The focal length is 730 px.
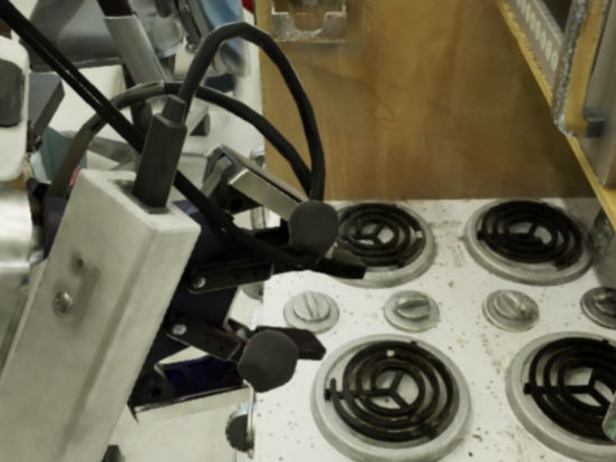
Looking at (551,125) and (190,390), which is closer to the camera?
(190,390)

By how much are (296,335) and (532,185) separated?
505mm

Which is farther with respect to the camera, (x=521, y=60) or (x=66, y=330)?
(x=521, y=60)

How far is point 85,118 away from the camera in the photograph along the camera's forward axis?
2.098 metres

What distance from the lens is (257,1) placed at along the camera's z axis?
686 mm

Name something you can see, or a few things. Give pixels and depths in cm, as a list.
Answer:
- oven knob (242, 442): 65.9 cm
- hob knob (519, 310): 67.3 cm

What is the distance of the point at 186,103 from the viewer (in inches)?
8.34

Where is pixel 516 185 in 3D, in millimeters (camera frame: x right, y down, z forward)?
(236, -51, 821)

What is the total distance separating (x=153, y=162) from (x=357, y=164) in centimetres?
60.4

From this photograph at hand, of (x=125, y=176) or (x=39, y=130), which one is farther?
(x=39, y=130)

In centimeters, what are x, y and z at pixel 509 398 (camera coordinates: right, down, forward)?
(17.0, 14.2, 61.2)

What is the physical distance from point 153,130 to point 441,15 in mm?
543

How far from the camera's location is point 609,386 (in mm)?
610

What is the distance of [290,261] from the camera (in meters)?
0.255

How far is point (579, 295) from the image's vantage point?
710 millimetres

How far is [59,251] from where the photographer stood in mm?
224

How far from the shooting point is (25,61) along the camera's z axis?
0.964ft

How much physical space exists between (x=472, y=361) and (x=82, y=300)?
49.1cm
